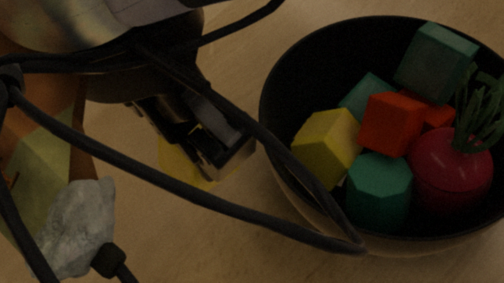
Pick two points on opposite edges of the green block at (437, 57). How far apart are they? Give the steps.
Actual size ≈ 4.6 cm
Opposite edges: (417, 94), (452, 32)
Apparent size = √((452 - 417)² + (94 - 32)²) = 71 px
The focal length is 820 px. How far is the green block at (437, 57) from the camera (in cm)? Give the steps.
Distance from the camera = focal length · actual size / apparent size = 820 · 4.6 / 71 = 53.1 cm
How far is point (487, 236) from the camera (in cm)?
51.9
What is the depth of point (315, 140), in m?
0.507
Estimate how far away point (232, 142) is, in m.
0.372
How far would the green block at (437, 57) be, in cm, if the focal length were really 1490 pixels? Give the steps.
Distance from the camera = focal length · actual size / apparent size = 1490 · 4.6 / 71 = 96.5 cm
